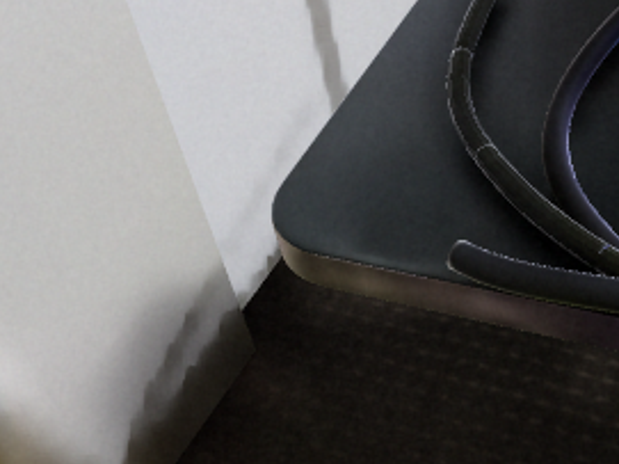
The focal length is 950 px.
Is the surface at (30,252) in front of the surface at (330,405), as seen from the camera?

Yes.

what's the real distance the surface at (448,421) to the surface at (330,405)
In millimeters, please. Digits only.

136

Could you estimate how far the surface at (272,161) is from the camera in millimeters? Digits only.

1197

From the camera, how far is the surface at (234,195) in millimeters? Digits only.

1141

